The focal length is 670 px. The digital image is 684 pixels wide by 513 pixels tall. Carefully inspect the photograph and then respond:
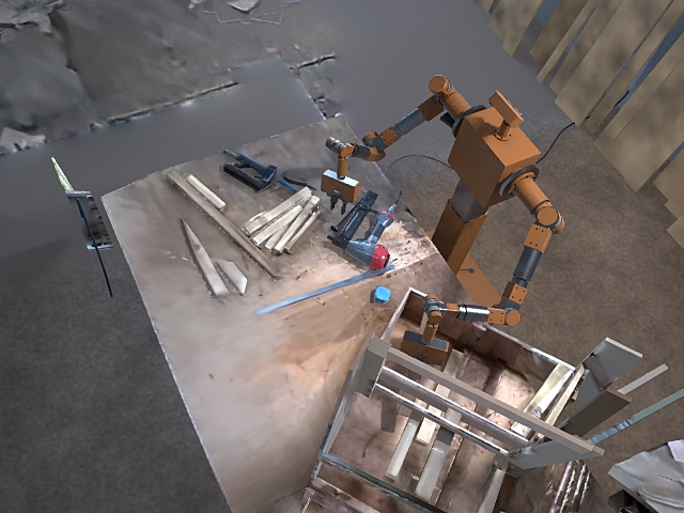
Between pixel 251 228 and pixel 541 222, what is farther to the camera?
pixel 251 228

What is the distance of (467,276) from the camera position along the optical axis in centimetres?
348.7

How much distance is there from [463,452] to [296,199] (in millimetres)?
1262

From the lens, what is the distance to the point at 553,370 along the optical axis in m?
2.478

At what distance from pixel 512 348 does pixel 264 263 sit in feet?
3.394

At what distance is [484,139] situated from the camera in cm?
250.9

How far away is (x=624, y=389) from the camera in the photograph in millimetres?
2114

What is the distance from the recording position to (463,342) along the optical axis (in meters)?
2.678

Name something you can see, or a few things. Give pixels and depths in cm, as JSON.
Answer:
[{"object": "light wooden slat", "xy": [454, 360], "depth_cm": 260.6}, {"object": "long metal ruler", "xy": [296, 298], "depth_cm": 268.9}, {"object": "light wood wedge", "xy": [198, 253], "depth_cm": 272.6}, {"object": "long wooden stick", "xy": [229, 227], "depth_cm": 281.7}]

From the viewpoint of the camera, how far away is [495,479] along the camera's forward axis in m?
2.076

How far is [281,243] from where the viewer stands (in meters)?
2.796

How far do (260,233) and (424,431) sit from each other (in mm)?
1045

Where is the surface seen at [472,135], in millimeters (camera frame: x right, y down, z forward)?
(498, -461, 2556)

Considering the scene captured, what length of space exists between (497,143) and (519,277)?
0.506 meters

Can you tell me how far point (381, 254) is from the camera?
2.749m

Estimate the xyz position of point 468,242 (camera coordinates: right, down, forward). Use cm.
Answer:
(57.3, -6.5, 304.2)

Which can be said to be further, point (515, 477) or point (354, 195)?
point (354, 195)

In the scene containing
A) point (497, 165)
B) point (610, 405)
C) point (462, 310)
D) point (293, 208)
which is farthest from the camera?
point (293, 208)
